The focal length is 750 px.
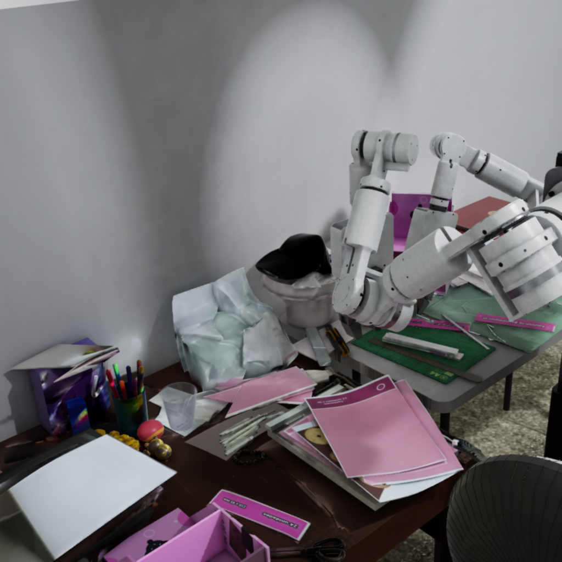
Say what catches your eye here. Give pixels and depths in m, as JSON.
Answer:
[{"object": "black cap", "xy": [315, 258], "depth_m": 1.980}, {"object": "pink printed sheet", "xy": [387, 440], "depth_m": 1.576}, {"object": "pink label strip", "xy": [281, 523], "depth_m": 1.455}, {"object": "plastic bags", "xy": [232, 343], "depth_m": 1.890}, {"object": "white paper", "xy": [78, 500], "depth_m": 1.455}, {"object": "papers", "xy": [95, 356], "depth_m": 1.723}]

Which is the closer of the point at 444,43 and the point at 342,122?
the point at 342,122

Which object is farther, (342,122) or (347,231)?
(342,122)

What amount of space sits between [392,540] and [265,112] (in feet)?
3.748

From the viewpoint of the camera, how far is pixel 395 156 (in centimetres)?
153.0

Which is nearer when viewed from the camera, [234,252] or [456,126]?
[234,252]

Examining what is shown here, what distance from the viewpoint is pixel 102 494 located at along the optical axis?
1.466 m

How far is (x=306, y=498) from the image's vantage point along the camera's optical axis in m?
1.519

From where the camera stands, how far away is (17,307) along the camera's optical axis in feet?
5.528

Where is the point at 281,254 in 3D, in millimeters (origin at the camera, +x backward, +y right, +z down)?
(-2019, 1, -72)

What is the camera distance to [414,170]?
8.412 ft

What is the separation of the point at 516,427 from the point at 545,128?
1.233 metres

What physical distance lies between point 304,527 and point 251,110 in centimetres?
108.5

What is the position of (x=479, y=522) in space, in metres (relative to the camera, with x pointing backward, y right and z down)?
(-1.226, 0.325, 0.395)

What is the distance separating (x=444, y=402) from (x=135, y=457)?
71.3 cm

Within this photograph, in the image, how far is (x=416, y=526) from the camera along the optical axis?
1.531m

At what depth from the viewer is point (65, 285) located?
1.753m

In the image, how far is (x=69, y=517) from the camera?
141.8cm
